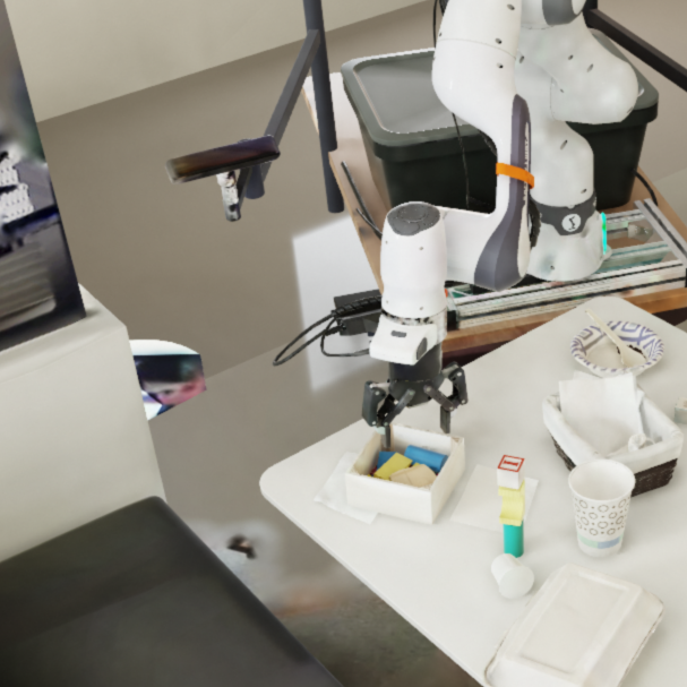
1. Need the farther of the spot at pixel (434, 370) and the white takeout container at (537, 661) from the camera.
spot at pixel (434, 370)
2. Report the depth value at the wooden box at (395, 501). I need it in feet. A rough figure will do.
6
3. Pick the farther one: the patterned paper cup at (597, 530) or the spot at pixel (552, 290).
spot at pixel (552, 290)
